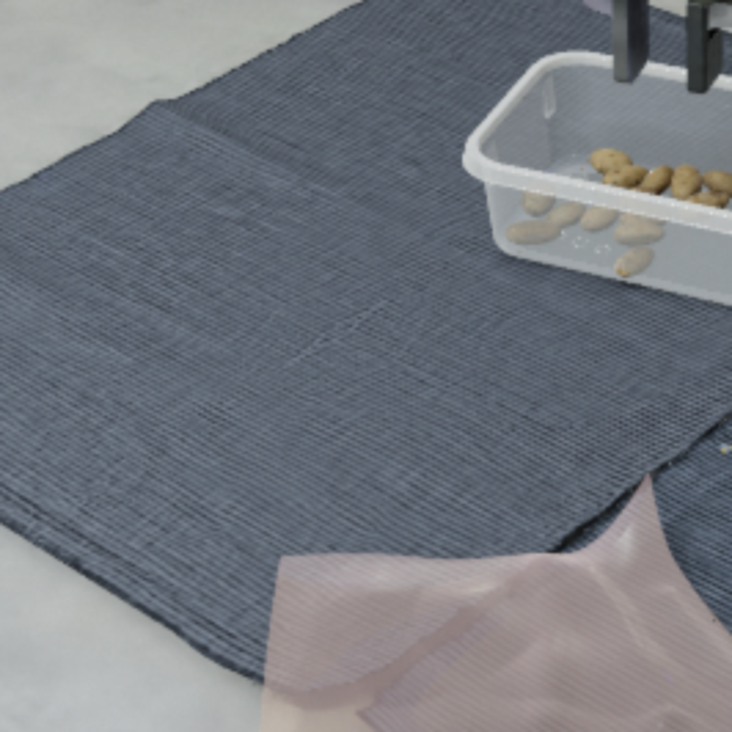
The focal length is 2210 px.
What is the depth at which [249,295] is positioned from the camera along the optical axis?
87.5 cm

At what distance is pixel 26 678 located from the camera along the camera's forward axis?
27.92 inches

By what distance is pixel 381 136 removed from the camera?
0.97 metres

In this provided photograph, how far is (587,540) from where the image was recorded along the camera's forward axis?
74.5 centimetres

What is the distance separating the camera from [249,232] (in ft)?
3.00

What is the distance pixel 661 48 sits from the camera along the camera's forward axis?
1026 mm

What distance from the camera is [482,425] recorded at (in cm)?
80.1

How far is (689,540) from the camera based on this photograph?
74.5 centimetres

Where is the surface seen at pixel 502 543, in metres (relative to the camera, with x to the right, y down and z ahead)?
(0.045, 0.059, 0.747)

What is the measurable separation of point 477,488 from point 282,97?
0.970 ft

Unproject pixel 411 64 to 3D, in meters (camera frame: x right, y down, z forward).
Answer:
(0.021, -0.140, 1.024)

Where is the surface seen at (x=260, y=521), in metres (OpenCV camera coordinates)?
(-0.036, 0.053, 0.763)

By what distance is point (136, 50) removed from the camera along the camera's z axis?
3.462ft

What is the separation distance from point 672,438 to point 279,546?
0.15 meters
